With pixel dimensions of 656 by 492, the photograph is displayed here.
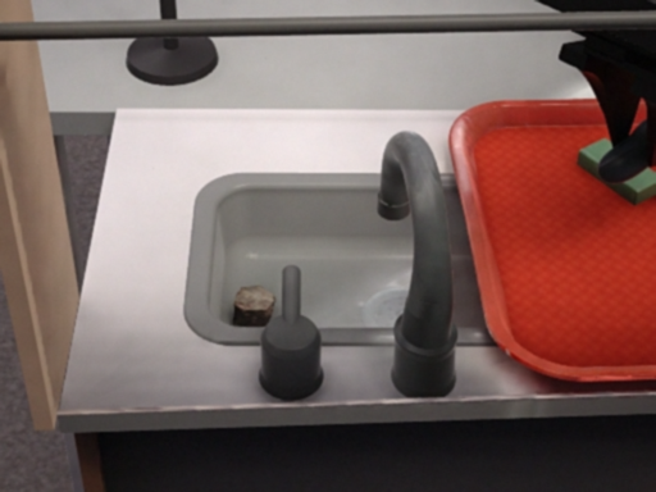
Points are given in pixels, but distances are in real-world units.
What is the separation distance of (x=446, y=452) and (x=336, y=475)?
79 millimetres

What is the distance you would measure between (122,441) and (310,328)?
168 mm

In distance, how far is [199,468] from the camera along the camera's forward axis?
0.88 meters

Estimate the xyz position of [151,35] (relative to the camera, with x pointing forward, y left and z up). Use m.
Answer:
(0.621, 0.086, 0.103)

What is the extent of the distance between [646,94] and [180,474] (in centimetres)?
40.6

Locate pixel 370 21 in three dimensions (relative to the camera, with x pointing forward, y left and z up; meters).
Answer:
(0.625, -0.021, 0.111)

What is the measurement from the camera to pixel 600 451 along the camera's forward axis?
0.88 m

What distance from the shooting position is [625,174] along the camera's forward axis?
0.86 m

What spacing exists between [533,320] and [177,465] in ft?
0.87

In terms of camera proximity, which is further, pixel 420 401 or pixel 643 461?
pixel 643 461

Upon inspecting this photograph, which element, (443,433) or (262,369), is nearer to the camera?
(262,369)

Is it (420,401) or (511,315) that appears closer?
(420,401)

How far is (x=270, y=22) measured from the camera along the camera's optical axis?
62.3 centimetres

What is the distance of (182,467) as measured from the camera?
0.88 m

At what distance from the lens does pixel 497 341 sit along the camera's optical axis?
81.7 cm

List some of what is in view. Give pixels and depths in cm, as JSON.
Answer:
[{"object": "tap knob", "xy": [282, 342], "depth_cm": 78.1}, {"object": "brown grey rock", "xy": [246, 309], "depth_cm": 91.7}]

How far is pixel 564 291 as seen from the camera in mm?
872

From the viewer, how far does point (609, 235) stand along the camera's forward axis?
3.008 ft
